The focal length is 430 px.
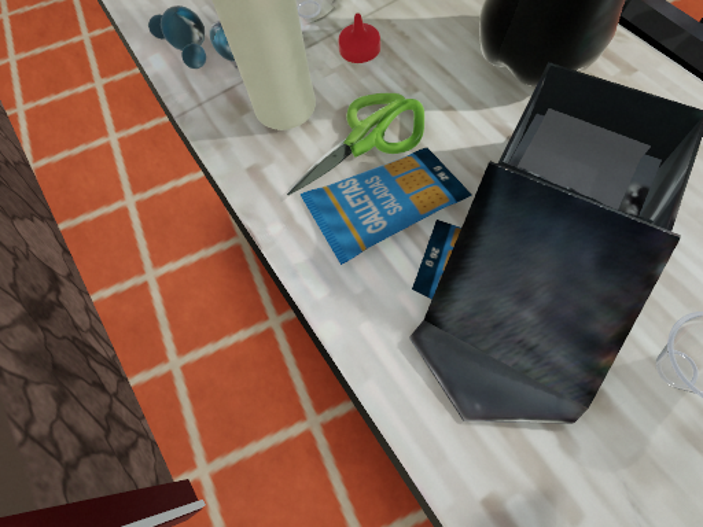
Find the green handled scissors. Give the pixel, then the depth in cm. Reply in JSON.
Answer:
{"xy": [363, 144], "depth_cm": 35.0}

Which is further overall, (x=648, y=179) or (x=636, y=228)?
(x=648, y=179)

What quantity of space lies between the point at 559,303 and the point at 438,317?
74mm

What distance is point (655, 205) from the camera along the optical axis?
27.4 centimetres

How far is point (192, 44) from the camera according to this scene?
393mm

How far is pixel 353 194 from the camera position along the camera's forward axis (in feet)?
1.092

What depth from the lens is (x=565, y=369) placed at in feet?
0.874

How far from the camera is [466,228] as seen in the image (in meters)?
0.272

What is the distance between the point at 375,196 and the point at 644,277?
0.590ft

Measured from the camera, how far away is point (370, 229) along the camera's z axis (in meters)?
0.318

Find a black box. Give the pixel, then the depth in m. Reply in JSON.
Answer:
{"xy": [584, 277], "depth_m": 0.251}

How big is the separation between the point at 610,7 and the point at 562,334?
0.230 m

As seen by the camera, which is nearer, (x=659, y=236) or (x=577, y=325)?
(x=659, y=236)

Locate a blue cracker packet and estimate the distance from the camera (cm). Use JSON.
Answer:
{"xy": [375, 218], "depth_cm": 32.1}

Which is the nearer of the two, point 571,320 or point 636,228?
point 636,228

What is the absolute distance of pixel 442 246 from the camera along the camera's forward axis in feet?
1.036

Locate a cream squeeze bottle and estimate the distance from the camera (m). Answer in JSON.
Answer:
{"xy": [289, 96], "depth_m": 0.340}

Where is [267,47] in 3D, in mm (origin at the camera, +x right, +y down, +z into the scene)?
(-58, -148, 295)

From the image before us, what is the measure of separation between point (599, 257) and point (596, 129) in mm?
99

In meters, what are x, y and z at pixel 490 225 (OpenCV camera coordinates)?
(0.086, -0.023, 0.266)

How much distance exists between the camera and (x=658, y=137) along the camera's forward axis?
28.7 cm
